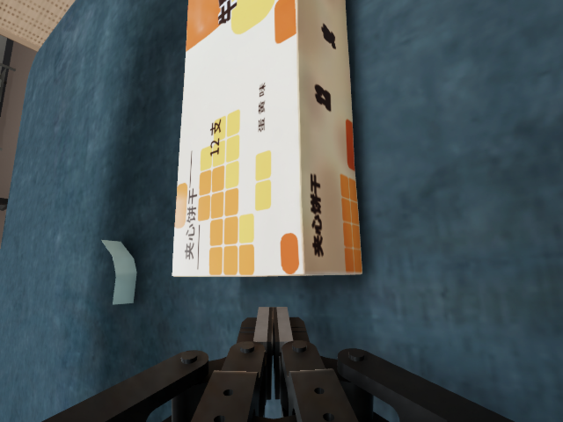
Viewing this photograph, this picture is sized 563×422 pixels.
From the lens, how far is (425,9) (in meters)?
0.162

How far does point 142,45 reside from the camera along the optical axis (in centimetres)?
36.1

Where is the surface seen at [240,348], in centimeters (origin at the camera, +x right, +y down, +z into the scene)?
(-1.4, 4.6, 10.6)

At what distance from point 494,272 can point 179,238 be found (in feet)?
0.491

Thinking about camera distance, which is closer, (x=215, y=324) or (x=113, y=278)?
(x=215, y=324)

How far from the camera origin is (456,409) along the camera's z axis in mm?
79

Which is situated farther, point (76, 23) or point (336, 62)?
point (76, 23)

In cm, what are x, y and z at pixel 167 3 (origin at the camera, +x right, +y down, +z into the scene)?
(-12.1, -22.1, 33.9)

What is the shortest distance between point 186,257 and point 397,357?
4.48 inches

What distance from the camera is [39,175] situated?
20.89 inches

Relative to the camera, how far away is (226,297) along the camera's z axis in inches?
8.57

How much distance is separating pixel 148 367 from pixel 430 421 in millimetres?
245

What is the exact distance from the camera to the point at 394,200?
15.7 cm

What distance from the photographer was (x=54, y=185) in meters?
0.474

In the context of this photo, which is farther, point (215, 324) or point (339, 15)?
point (215, 324)

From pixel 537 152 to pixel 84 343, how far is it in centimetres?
40.9

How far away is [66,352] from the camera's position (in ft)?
1.181

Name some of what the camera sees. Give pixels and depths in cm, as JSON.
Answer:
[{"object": "strip", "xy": [127, 265], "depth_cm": 29.1}, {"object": "box", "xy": [276, 140], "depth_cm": 14.1}]
